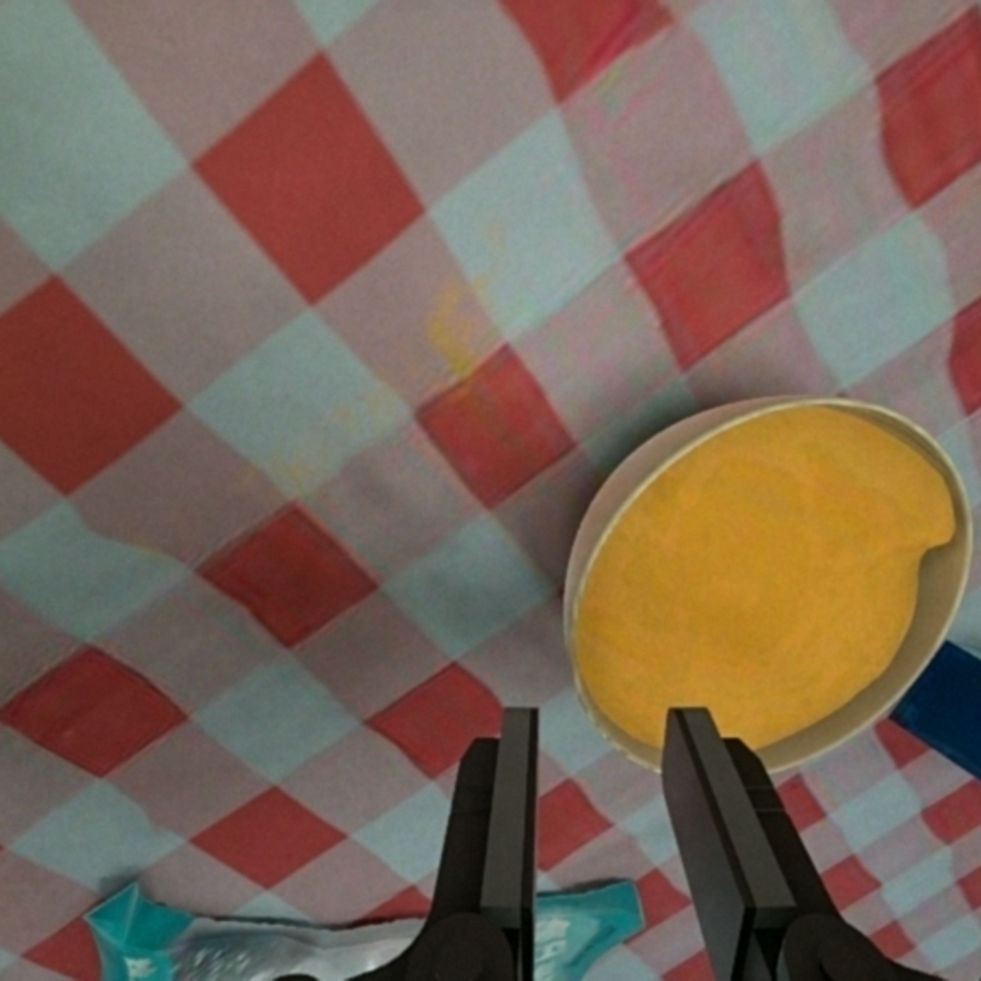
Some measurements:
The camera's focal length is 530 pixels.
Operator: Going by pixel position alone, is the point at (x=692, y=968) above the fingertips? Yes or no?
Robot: No.
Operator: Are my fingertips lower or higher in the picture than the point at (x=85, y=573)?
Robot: The fingertips are lower in the picture.
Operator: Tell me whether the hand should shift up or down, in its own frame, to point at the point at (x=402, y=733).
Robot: It's down.
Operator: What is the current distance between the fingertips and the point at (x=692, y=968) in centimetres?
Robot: It measures 30.9 cm.
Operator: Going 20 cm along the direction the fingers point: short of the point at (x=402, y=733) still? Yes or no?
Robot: no
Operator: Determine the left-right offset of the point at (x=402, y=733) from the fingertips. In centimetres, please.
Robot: 6.6 cm left or so.
